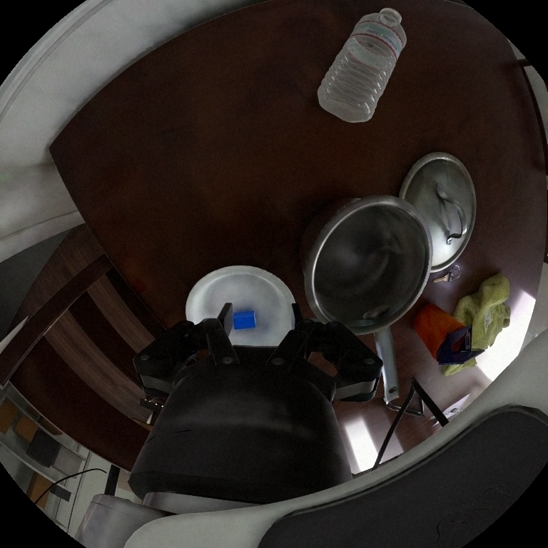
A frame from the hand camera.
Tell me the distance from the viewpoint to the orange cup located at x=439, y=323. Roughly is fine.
approximately 0.30 meters

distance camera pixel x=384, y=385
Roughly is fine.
approximately 0.28 meters

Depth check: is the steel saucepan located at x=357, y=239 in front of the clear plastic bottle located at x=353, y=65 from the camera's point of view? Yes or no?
no

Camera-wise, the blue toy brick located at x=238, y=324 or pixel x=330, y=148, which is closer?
pixel x=330, y=148

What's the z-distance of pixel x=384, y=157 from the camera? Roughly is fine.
approximately 0.24 meters

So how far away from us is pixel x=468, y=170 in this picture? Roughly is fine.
approximately 0.25 meters

